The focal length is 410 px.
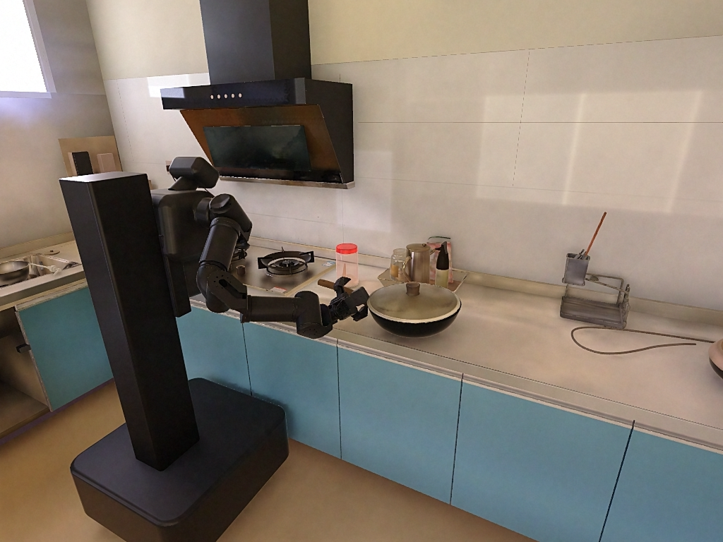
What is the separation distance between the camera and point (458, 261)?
187.4 cm

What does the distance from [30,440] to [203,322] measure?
1.085 metres

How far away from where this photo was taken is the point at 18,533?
1.562m

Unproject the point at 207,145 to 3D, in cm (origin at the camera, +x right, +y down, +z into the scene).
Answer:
(-79.0, -64.5, 210.0)

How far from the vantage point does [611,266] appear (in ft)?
5.210

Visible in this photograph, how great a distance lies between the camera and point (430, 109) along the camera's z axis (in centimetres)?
171.3

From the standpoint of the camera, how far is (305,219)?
2.202 meters

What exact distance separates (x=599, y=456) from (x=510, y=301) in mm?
638

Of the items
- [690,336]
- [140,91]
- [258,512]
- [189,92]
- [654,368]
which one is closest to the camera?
[654,368]

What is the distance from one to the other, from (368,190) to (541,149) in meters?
0.777

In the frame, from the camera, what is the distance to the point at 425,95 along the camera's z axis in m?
1.704

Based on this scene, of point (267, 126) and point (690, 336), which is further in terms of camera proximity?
point (267, 126)

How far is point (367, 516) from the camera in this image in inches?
63.64

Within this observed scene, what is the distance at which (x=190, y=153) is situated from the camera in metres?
2.438

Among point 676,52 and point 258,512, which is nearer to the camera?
point 676,52

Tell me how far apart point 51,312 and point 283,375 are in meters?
1.222

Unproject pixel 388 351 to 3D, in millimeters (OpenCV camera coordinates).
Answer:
(93, 278, 1401)
